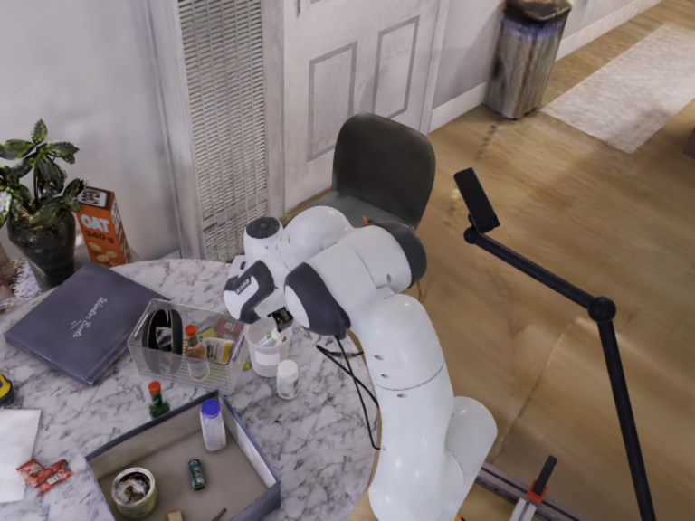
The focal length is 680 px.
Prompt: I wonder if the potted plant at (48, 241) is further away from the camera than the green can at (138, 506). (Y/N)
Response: Y

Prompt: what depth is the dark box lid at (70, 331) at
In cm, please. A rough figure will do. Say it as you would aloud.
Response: one hundred seventy-three centimetres

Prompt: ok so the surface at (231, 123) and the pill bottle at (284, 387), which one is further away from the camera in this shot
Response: the surface at (231, 123)

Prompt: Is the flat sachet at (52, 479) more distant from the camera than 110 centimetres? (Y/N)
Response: Y

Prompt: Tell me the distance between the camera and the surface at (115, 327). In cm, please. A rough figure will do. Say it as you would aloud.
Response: one hundred seventy-six centimetres

